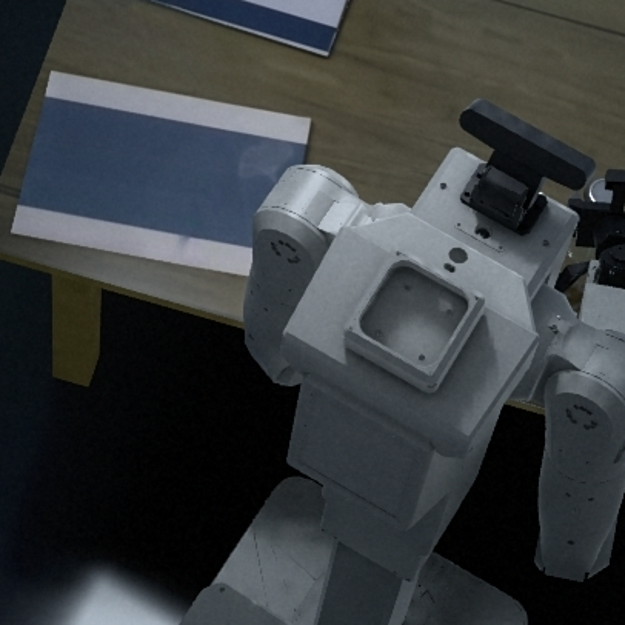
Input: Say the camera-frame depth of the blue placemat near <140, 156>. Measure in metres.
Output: That's 4.44 meters.
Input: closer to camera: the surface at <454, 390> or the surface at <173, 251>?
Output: The nearer one is the surface at <454, 390>.
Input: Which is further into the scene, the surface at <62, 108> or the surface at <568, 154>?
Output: Probably the surface at <62, 108>.
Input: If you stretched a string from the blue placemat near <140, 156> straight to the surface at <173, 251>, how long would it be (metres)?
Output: I'd say 0.18 meters.
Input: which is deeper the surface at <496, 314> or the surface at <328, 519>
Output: The surface at <328, 519> is further away.
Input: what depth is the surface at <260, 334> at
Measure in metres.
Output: Depth: 3.77 meters.
